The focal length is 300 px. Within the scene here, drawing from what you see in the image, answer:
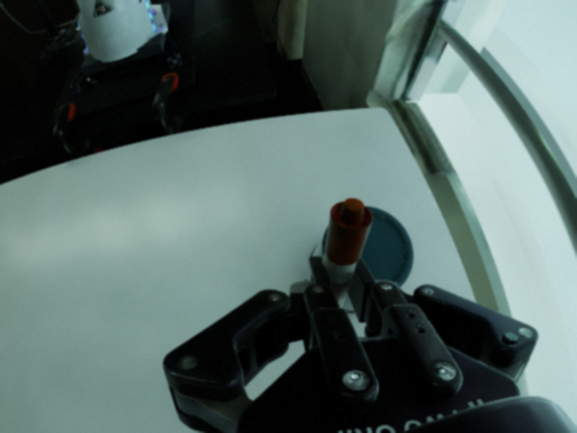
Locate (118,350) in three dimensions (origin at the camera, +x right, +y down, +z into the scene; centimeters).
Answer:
(-21.4, 16.9, 30.7)

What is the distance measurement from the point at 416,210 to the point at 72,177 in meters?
0.554

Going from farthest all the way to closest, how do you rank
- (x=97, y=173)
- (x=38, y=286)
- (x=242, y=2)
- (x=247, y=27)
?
(x=242, y=2) → (x=247, y=27) → (x=97, y=173) → (x=38, y=286)

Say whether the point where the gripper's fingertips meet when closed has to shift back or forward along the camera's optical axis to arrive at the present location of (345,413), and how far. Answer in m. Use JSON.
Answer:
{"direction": "back", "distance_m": 0.107}

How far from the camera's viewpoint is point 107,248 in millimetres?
362

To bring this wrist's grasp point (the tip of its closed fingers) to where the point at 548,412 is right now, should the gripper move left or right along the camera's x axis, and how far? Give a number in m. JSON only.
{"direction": "right", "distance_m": 0.016}

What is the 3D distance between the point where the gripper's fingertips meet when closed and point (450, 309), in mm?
75

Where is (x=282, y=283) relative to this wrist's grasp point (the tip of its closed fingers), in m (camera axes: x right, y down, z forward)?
(-0.033, 0.050, 0.188)

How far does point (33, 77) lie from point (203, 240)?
1.468 meters

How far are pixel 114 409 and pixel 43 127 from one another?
1.742ft

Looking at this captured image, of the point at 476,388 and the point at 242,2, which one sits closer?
the point at 476,388

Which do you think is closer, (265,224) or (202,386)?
(202,386)

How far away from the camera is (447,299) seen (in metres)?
0.107

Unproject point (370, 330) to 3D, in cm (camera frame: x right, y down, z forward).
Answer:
(3.7, 5.2, 12.4)

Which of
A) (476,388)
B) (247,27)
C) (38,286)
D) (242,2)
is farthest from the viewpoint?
(242,2)

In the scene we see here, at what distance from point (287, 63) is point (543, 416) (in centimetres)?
186.9

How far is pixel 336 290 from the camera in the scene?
0.155m

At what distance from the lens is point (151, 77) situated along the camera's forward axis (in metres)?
0.471

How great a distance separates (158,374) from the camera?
0.299 m

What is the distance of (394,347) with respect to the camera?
0.276ft

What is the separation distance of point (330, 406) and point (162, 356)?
31.9 centimetres

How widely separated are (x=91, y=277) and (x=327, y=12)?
1.287 m

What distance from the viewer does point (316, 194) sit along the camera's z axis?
407 millimetres

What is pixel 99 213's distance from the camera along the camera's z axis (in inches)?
15.08

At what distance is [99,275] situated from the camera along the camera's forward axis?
13.59 inches

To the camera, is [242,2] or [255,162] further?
[242,2]

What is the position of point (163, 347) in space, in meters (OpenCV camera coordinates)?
(-0.151, 0.159, 0.314)
